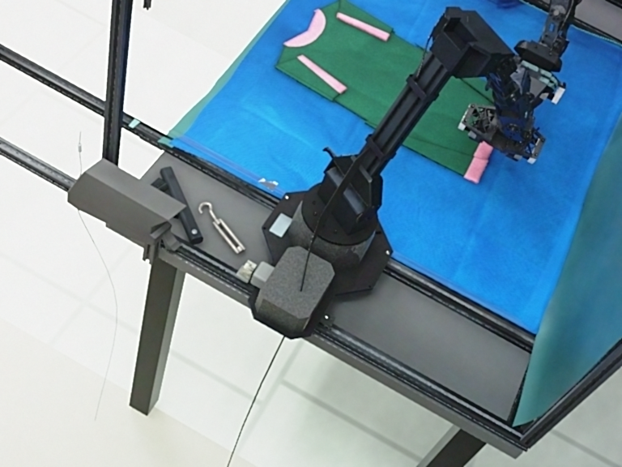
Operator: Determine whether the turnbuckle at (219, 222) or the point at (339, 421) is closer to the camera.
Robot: The turnbuckle at (219, 222).
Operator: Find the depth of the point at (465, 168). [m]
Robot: ~1.65 m.
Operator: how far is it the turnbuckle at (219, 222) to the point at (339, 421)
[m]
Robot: ~0.84 m.
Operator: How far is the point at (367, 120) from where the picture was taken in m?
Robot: ~1.67 m.
